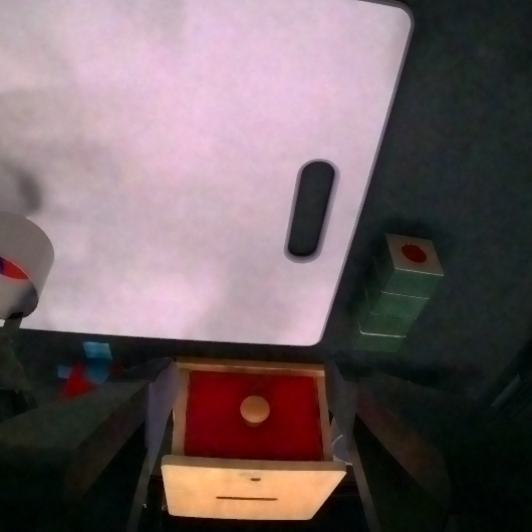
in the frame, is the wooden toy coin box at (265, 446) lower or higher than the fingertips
Lower
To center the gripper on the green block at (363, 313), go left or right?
Right
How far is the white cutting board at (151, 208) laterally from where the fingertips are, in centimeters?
6 cm left
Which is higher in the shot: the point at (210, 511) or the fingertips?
The fingertips
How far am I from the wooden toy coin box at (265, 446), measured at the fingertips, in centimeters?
~25 cm
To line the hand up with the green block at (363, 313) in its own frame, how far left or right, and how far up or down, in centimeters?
8 cm right, 8 cm down
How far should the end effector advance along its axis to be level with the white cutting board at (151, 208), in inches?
~6 in
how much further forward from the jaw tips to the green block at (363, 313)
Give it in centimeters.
~17 cm
